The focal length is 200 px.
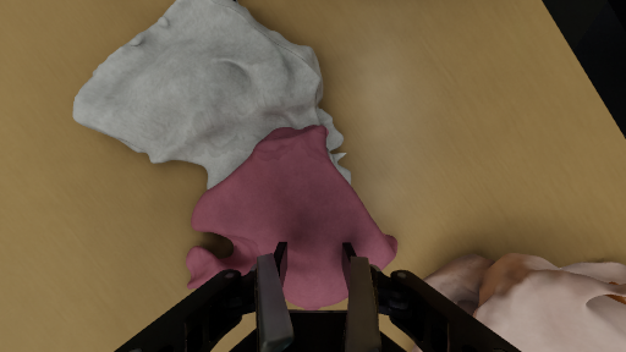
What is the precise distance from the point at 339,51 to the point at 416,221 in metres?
0.20

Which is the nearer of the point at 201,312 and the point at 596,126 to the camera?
the point at 201,312

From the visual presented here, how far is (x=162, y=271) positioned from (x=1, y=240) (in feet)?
0.59

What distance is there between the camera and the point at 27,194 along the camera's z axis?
22.1 cm

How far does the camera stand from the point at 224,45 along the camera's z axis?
0.17 m

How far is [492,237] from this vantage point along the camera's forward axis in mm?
229

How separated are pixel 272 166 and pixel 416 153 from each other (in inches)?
6.25

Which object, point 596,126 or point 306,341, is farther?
point 596,126

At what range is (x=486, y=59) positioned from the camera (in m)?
0.21

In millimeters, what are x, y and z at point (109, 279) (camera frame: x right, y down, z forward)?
(-230, 117, 229)

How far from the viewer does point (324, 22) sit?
21.0 centimetres

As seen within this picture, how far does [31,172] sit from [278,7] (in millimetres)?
319

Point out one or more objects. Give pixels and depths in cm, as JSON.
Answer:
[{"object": "white grey towel", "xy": [143, 91], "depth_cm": 17.5}]

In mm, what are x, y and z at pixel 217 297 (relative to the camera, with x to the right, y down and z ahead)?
(-46, 59, 97)

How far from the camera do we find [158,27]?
0.19 m

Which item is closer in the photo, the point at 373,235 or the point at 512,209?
the point at 373,235

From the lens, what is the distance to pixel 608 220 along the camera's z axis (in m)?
0.23

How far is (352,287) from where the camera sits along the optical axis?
0.09 m
